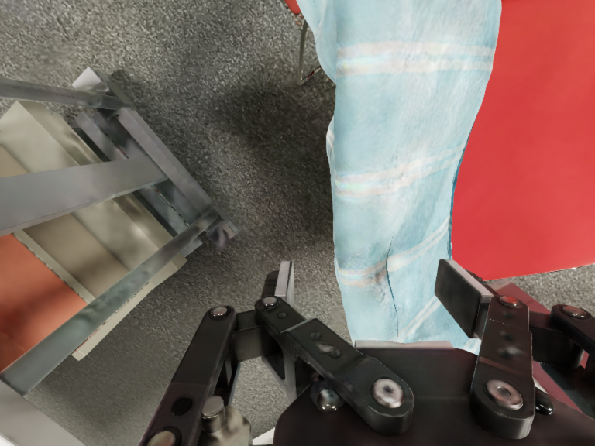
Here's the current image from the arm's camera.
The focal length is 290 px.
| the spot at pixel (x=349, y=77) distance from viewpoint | 13 cm |
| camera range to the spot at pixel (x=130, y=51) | 83 cm |
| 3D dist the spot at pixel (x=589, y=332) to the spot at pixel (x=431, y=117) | 11 cm |
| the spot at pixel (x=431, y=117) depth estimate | 15 cm |
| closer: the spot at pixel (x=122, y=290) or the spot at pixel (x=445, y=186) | The spot at pixel (x=445, y=186) |
